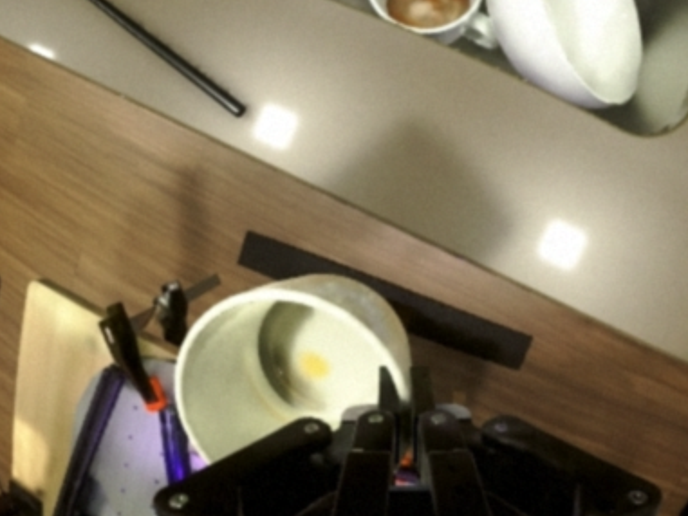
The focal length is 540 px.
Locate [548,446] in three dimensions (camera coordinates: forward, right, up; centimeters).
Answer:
(13.7, 5.5, -5.3)

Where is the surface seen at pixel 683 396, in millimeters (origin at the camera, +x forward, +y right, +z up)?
(1111, 814, -353)

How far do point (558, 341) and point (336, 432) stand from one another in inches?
43.92

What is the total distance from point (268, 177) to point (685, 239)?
1.07 m

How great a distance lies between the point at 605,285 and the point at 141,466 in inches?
19.97

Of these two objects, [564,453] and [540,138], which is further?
[540,138]

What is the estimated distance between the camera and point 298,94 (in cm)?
26.9

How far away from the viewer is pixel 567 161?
0.25m

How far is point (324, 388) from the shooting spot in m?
0.25

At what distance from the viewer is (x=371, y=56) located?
0.26 meters

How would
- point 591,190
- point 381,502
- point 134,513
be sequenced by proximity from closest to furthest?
point 381,502 < point 591,190 < point 134,513

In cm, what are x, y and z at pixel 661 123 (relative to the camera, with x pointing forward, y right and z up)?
(28.1, 19.1, 8.0)

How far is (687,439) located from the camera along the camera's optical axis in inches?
44.28

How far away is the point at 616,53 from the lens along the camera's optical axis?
37.8 centimetres

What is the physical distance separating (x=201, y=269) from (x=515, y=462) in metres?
1.22

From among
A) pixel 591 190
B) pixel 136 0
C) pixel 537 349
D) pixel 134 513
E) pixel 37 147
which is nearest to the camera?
pixel 591 190

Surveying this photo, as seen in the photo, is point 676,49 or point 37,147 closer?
point 676,49

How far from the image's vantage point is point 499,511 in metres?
0.12

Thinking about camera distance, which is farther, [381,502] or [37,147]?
[37,147]

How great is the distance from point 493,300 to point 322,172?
0.97 metres

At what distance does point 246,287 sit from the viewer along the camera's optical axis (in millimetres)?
1288

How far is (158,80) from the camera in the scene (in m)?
0.28

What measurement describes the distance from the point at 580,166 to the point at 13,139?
1.61 metres
